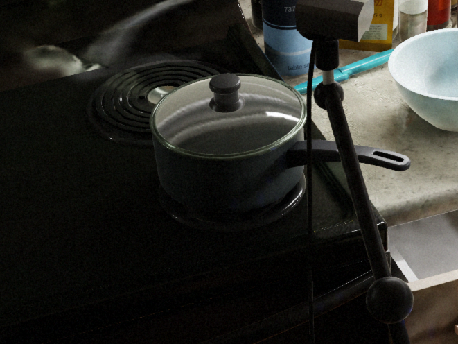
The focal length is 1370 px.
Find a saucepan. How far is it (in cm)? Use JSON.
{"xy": [222, 186], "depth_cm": 160.8}
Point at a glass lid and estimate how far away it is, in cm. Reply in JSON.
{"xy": [231, 106], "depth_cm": 163.1}
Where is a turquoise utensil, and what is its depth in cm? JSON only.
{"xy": [380, 59], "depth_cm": 197.9}
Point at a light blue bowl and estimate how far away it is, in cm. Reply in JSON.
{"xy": [450, 57], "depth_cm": 189.7}
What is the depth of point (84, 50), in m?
1.998
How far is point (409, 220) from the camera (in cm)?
172.9
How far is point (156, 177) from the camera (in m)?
1.746
